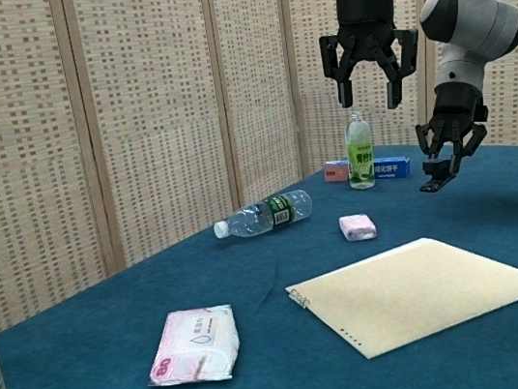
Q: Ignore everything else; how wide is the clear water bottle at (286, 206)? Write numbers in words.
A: Six centimetres
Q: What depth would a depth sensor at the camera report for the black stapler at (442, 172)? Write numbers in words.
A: Ninety-four centimetres
